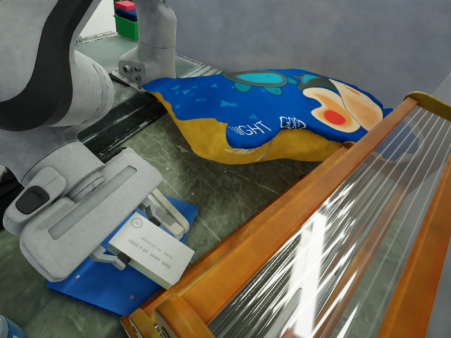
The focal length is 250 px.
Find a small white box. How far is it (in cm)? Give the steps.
Pixel: (160, 255)
Opposite edges: (119, 229), (183, 272)
Size in pixels = √((183 − 119)² + (272 − 229)²) = 77 px
Physical size ≈ 11.0 cm
Depth = focal length × physical size / size in pixels = 250 × 11.0 / 77 = 35.7 cm
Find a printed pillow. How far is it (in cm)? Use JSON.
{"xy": [210, 109], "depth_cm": 48.0}
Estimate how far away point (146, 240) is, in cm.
35.7
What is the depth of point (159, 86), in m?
0.672
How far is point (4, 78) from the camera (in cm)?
19.7
